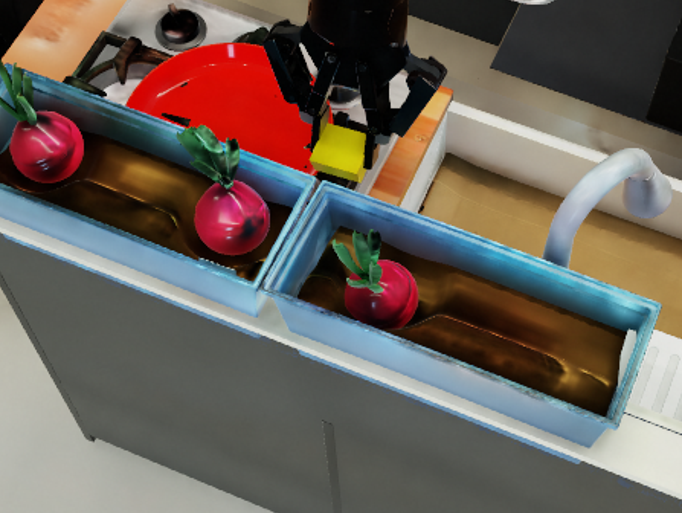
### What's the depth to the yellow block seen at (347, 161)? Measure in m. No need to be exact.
About 1.02 m

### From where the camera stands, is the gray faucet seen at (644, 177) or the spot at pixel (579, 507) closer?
The gray faucet seen at (644, 177)

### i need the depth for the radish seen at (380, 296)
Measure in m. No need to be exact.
About 0.91 m

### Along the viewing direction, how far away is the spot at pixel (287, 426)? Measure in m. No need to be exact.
About 1.27 m

